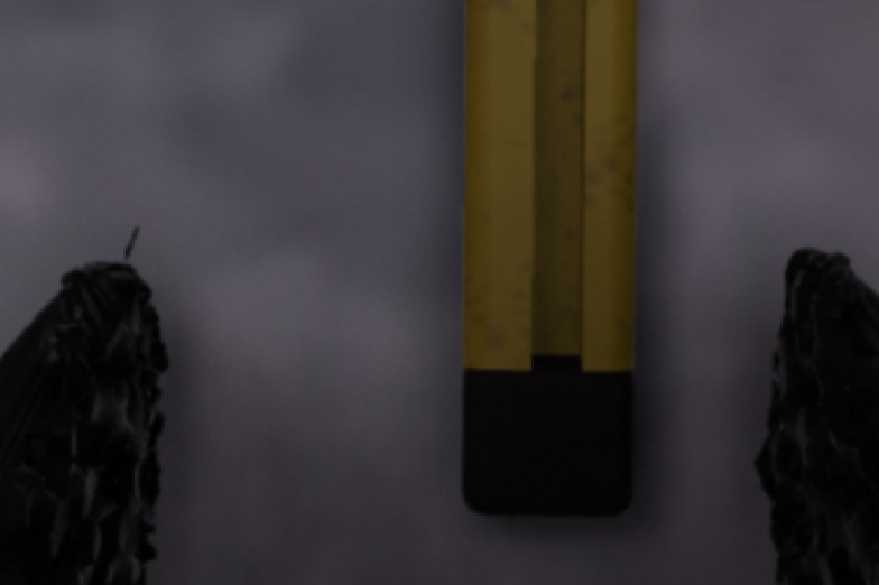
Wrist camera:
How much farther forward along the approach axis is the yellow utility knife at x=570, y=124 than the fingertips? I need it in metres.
0.017 m

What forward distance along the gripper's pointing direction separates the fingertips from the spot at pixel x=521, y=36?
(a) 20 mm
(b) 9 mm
a

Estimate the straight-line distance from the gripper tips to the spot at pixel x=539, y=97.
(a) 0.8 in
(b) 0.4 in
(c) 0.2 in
a

